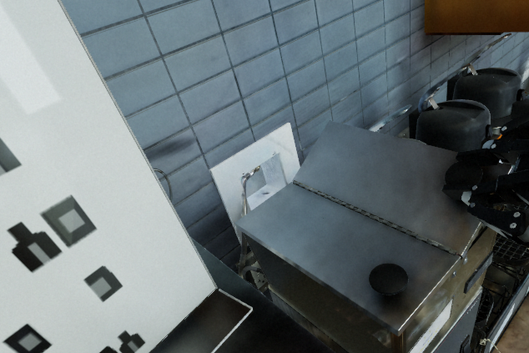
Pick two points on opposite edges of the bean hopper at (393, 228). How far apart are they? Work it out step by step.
Real size ≈ 28.9 cm
Edges: (305, 159), (475, 292)
Size in the image = √((475 − 305)² + (292 − 159)²) = 216 px
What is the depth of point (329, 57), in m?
0.666
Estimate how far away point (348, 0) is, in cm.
65.0
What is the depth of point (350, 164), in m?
0.483
